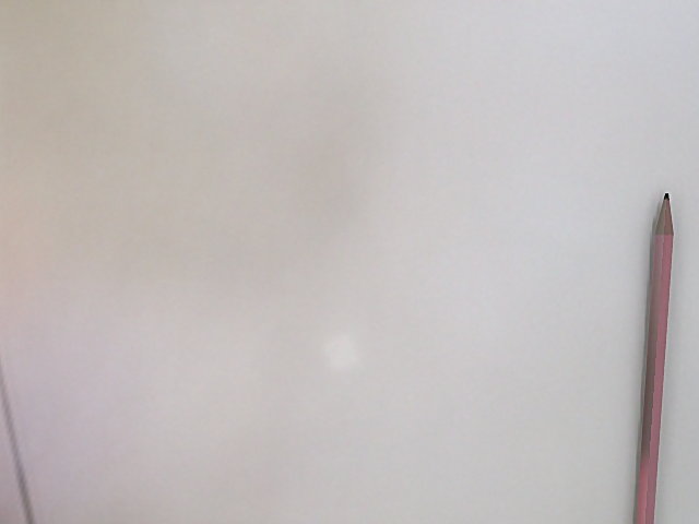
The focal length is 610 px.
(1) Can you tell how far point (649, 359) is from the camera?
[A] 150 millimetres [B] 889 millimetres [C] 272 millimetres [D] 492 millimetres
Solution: C
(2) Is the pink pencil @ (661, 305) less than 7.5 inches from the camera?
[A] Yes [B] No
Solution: B
